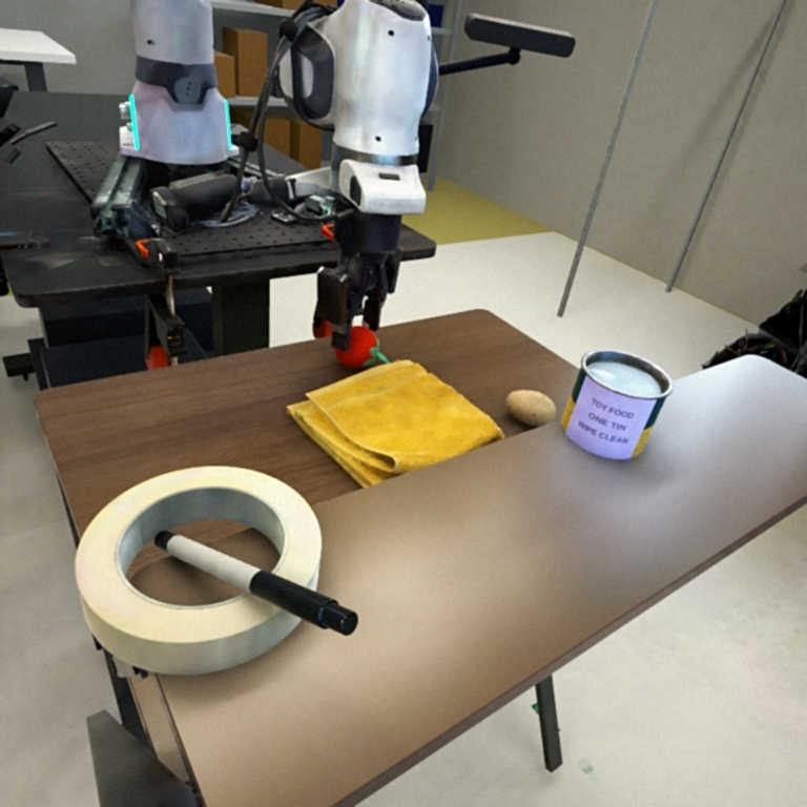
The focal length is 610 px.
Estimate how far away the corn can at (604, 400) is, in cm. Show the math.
Actual size ≈ 6.1 cm
Edges: (572, 390), (656, 418)
Size in pixels = √((656 − 572)² + (418 − 390)²) = 89 px
Distance from the camera = focal length × actual size ÷ size in pixels = 610 × 6.1 ÷ 89 = 41.8 cm
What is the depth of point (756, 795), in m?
1.092
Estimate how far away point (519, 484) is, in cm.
41.1
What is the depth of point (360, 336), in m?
0.732
